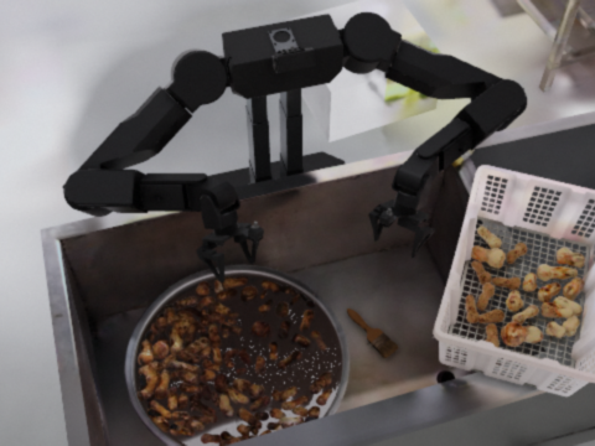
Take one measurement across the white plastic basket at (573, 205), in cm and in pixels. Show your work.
Physical size ~ 47.2 cm
Opposite edges: (512, 382), (562, 182)
Apparent size = sqrt((562 - 512)**2 + (382 - 182)**2) = 206 px
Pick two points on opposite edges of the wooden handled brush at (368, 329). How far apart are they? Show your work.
Physical size ~ 17.5 cm
Opposite edges: (347, 308), (392, 353)
Apparent size = sqrt((392 - 347)**2 + (353 - 308)**2) = 64 px
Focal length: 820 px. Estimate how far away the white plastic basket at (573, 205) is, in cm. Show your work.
Distance from the camera = focal length * physical size / apparent size = 820 * 47.2 / 206 = 187.9 cm
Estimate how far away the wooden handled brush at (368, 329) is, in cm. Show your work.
Distance from the camera = focal length * physical size / apparent size = 820 * 17.5 / 64 = 224.2 cm
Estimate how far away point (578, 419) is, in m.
2.07
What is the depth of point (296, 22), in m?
1.90
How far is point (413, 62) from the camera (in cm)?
191.8
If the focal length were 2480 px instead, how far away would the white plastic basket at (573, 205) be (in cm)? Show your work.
Distance from the camera = focal length * physical size / apparent size = 2480 * 47.2 / 206 = 568.2 cm
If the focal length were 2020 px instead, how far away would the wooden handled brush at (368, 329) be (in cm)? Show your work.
Distance from the camera = focal length * physical size / apparent size = 2020 * 17.5 / 64 = 552.3 cm
